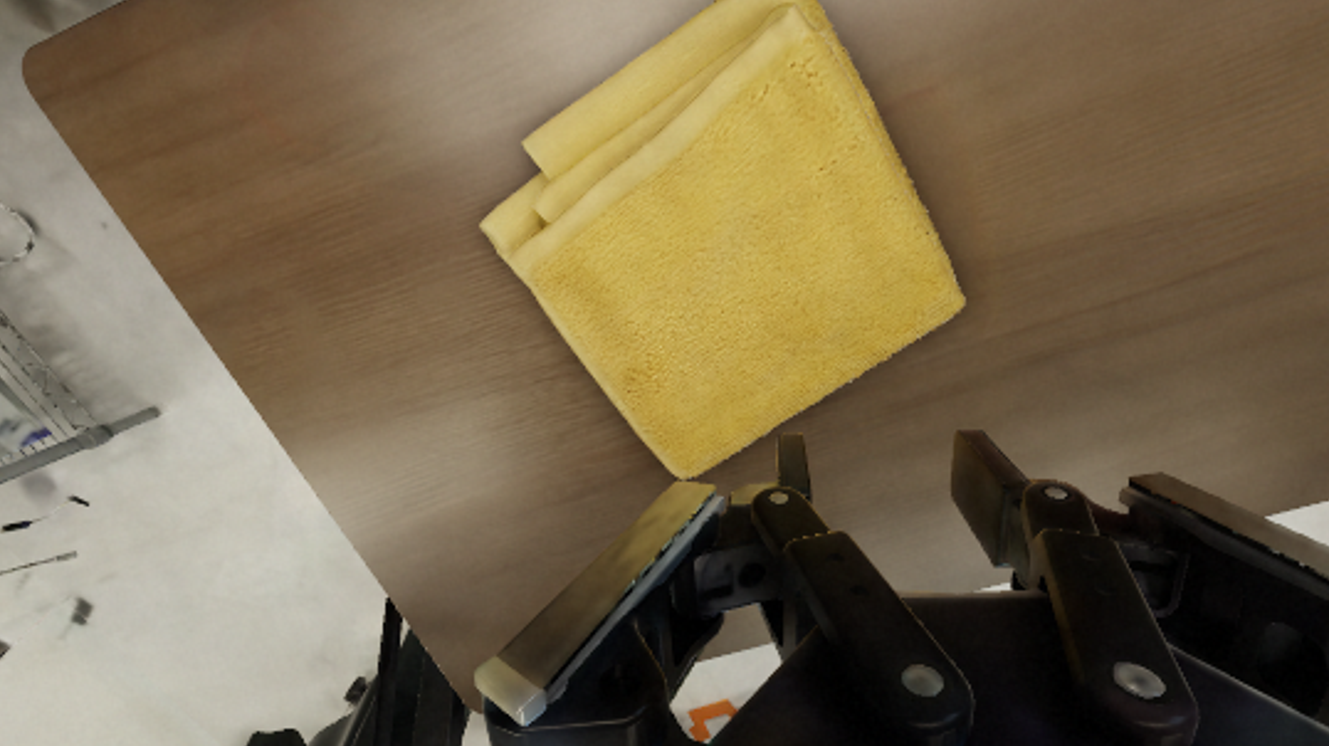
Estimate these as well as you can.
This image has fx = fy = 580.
What's the actual width of the yellow towel @ column 749, row 156? Use centimetres. No need to be exact. Number only.
19
In this picture, how far from the camera is the yellow towel @ column 749, row 156? Use centimetres. No need to be exact. Number only.
26
